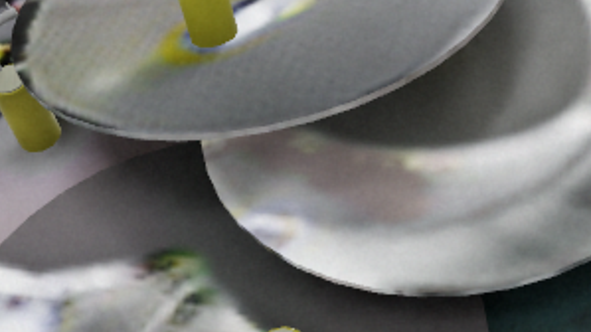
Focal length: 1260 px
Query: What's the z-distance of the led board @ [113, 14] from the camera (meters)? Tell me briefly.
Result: 0.20 m or so.
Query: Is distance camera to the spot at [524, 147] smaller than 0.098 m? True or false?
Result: false
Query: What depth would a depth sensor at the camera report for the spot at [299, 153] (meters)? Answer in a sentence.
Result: It's 0.19 m away.
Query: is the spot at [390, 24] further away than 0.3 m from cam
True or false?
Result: false
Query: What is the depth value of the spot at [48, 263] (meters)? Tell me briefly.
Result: Maybe 0.19 m.
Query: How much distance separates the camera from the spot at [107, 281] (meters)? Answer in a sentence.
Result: That's 0.19 m.
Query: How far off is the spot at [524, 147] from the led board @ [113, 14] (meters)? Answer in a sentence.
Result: It's about 0.07 m.
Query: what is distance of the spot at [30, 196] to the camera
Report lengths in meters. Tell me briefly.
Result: 0.20 m from the camera.
